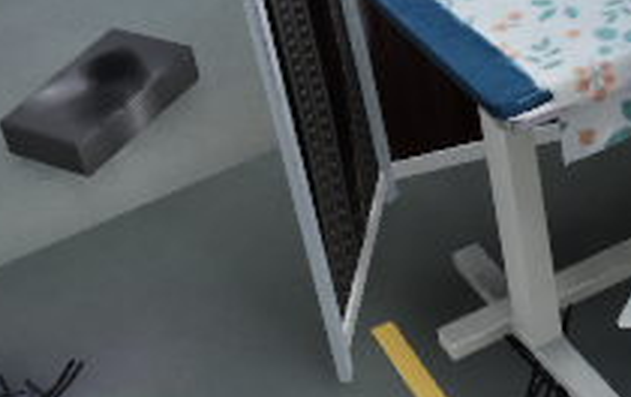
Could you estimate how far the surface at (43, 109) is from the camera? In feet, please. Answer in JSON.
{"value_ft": 11.6}
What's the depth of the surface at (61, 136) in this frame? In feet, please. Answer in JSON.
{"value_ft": 11.3}
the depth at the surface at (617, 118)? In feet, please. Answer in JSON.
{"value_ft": 7.4}
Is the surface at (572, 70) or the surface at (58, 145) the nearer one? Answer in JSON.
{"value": "surface at (572, 70)"}
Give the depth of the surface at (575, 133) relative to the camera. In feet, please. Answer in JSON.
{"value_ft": 7.3}
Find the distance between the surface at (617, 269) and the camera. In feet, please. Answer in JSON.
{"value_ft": 9.6}
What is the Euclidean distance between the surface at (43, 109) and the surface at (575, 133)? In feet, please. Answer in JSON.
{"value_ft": 5.3}
